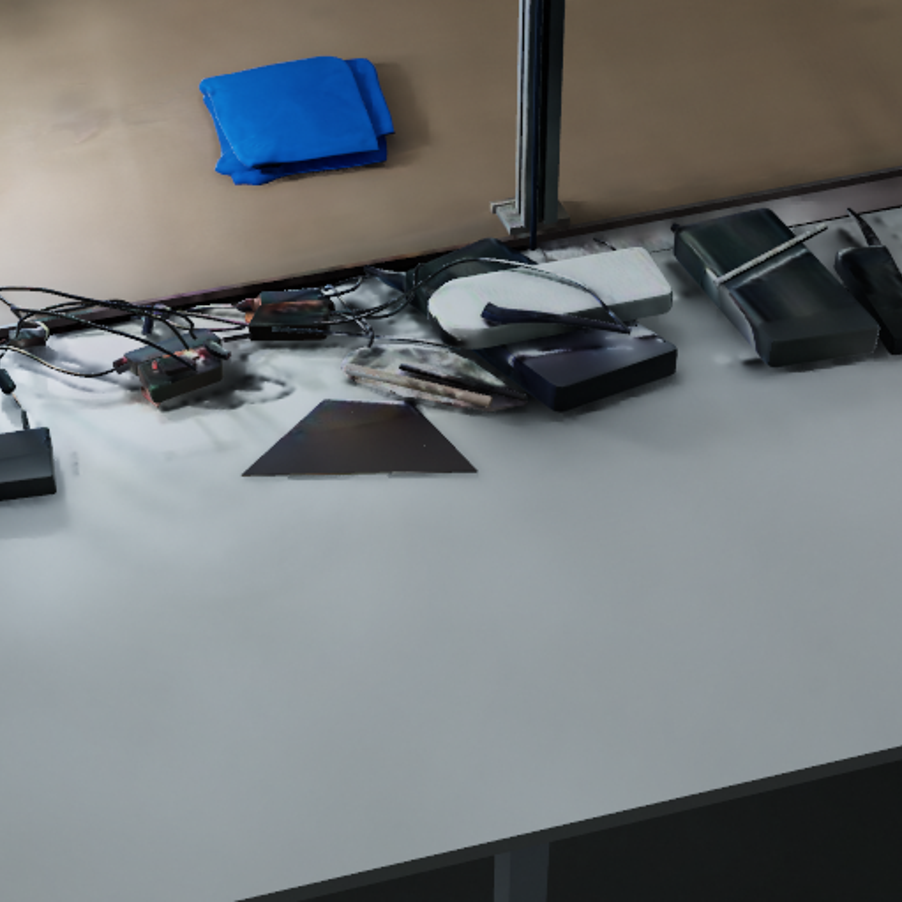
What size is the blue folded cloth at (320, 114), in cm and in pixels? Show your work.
Physical span ~ 20.4 cm
Opposite edges: (217, 133), (386, 102)
Span in the image = sqrt((386 - 217)**2 + (133 - 102)**2) = 172 px
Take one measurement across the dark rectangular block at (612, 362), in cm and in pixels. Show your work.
Physical span ~ 17.8 cm
Opposite edges: (513, 381), (677, 351)
Span in the image = sqrt((677 - 513)**2 + (381 - 351)**2) = 167 px
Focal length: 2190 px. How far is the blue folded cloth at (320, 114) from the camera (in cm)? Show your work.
Depth = focal length * physical span / span in the image = 2190 * 20.4 / 172 = 259.7 cm
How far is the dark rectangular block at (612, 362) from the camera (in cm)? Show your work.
Depth = focal length * physical span / span in the image = 2190 * 17.8 / 167 = 233.4 cm
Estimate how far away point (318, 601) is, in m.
2.165
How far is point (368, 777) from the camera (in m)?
2.028
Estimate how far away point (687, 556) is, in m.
2.213
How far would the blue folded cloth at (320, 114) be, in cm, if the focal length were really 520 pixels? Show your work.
Depth = focal length * physical span / span in the image = 520 * 20.4 / 172 = 61.7 cm
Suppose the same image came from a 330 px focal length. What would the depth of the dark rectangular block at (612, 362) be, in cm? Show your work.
Depth = focal length * physical span / span in the image = 330 * 17.8 / 167 = 35.2 cm
